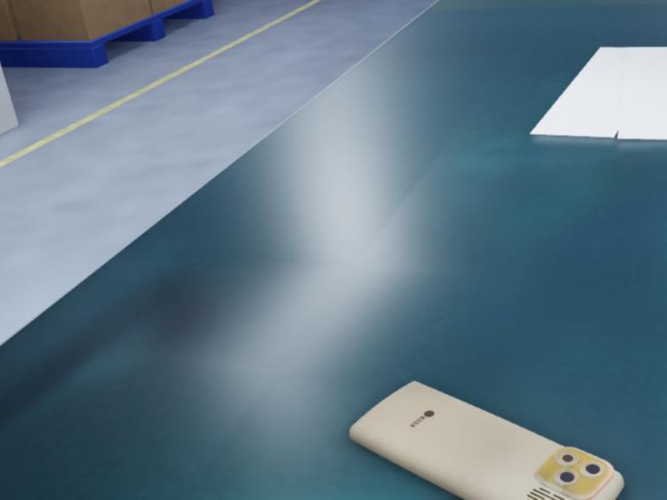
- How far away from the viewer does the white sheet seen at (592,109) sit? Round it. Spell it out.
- Eighty-eight centimetres
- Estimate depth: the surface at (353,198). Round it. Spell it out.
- Seventy-six centimetres
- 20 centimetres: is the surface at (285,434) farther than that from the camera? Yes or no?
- Yes
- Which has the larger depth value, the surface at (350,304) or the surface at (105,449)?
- The surface at (350,304)
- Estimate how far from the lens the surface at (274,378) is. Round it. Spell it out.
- Fifty-four centimetres
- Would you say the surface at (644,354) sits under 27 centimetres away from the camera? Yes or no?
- No
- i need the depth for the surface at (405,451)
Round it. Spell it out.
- Forty-five centimetres
